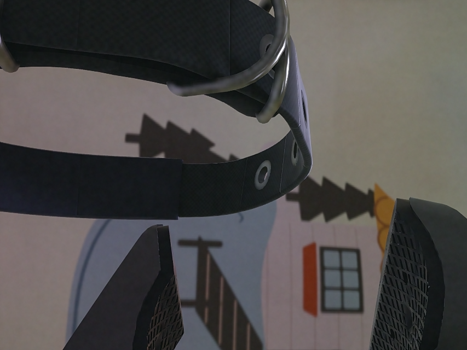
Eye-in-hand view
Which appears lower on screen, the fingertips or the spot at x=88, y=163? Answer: The fingertips
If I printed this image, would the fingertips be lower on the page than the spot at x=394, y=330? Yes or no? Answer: No
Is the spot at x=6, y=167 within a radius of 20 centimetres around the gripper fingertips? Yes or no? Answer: Yes
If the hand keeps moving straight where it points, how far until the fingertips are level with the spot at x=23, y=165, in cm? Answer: 5.1 centimetres
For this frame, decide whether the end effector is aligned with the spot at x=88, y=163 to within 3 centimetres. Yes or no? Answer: No
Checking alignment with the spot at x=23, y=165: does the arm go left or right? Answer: Left
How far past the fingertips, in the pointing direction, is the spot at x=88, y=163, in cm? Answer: 6.0 centimetres
